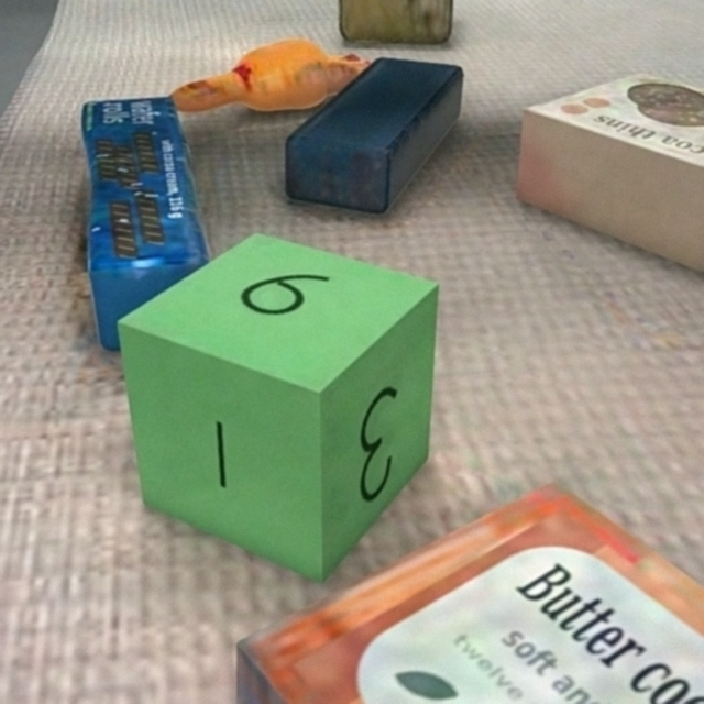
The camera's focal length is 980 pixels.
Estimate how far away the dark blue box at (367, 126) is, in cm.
55.5
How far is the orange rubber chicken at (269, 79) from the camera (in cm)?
61.8
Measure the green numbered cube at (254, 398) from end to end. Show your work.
Actual size ≈ 10.5 cm
Opposite edges: (123, 362), (428, 446)
Size in the image = √((428 − 123)² + (446 − 362)²) = 316 px
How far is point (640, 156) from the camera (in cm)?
45.5
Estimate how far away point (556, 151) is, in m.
0.492
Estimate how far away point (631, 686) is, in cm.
20.2
